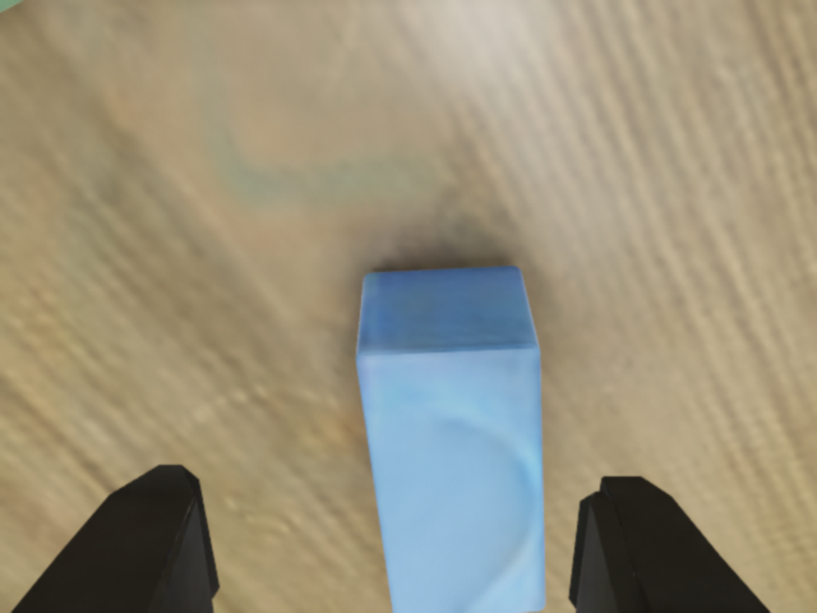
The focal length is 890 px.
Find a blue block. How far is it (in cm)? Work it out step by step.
Position in the image: (444, 466)
Edge pixels: (369, 446), (542, 437)
Apparent span = sqrt((542 - 369)**2 + (446 - 437)**2) = 173 px
Physical span ~ 2.9 cm
Depth = focal length * physical span / apparent span = 890 * 2.9 / 173 = 14.9 cm
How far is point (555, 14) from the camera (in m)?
0.14
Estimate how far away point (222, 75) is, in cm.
14.6
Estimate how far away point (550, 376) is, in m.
0.17
